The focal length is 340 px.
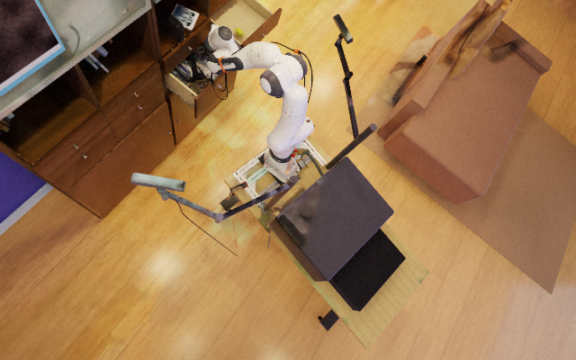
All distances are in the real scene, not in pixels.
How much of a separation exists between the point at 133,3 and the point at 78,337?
199.5cm

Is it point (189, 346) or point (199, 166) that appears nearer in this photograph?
point (189, 346)

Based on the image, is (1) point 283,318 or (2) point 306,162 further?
(1) point 283,318

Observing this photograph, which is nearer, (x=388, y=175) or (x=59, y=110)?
(x=59, y=110)

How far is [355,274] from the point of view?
6.073ft

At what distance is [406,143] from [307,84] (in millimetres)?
1022

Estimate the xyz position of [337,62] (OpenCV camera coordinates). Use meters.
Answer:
(0.476, -1.120, 3.241)

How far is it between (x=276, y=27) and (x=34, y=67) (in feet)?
8.240

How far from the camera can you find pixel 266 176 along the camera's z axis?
1974mm

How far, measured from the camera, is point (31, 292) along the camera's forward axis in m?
2.118

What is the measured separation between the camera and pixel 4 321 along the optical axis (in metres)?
2.044

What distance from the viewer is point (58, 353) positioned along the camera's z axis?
6.777 ft

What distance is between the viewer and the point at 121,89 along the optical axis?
1512 millimetres

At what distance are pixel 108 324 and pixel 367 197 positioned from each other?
1.814 metres

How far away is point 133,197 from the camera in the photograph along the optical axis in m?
2.429

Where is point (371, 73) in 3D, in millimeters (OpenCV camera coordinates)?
(810, -1037, 3306)

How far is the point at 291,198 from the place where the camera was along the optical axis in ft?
6.481
